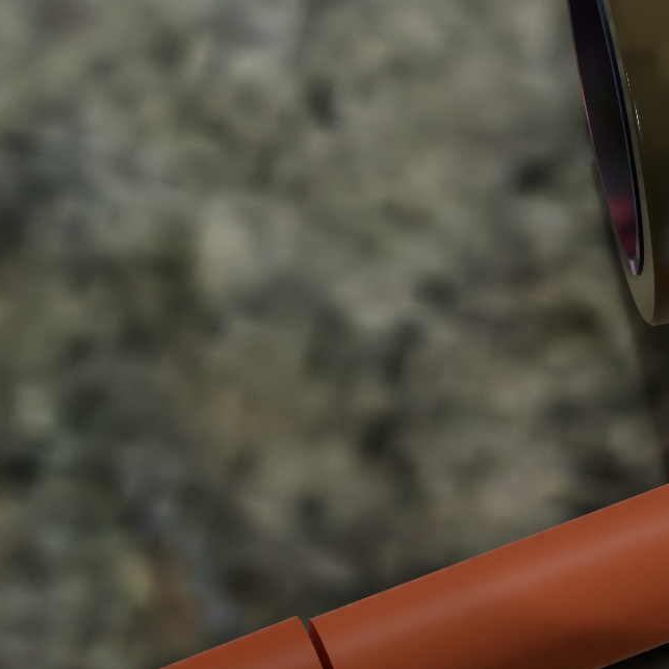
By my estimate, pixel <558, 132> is 61 cm from the camera.
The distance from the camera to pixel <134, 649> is 59 cm.
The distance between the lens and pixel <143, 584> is 59 cm.
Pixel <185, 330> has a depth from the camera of 60 cm.
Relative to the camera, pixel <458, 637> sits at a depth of 57 cm.
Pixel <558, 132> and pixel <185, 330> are 5 cm apart.
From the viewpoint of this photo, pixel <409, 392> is 60 cm away.
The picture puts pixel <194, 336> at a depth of 60 cm.
